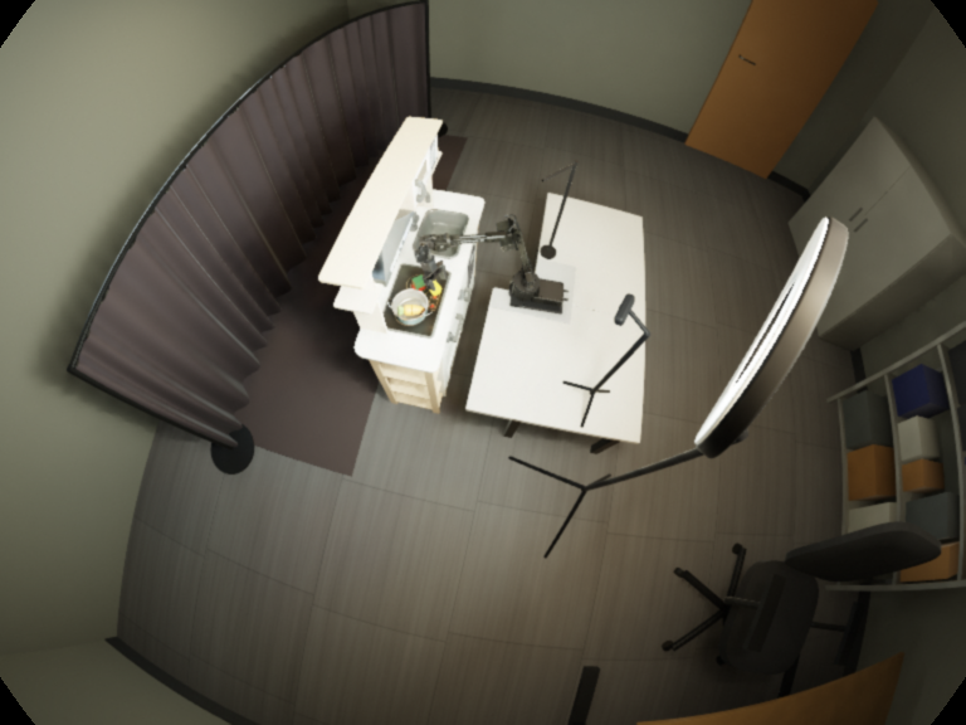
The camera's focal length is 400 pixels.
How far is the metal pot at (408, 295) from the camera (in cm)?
139.5
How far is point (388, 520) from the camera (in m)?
1.573
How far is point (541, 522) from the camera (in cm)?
160.8
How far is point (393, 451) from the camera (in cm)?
169.2
